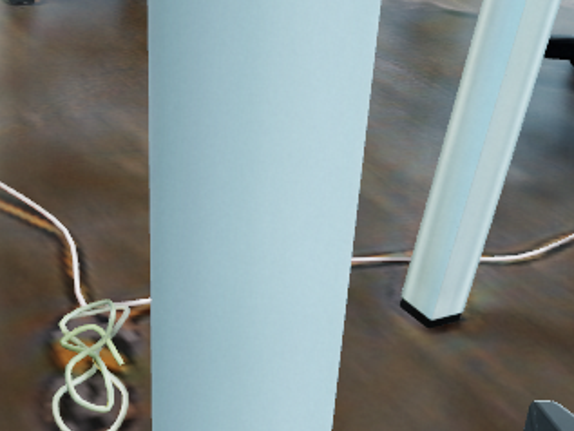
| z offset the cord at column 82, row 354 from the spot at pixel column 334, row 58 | 75.3 centimeters |
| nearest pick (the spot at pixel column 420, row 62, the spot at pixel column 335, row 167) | the spot at pixel column 335, row 167 |
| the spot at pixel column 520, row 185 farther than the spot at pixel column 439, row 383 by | 52.2 centimeters |
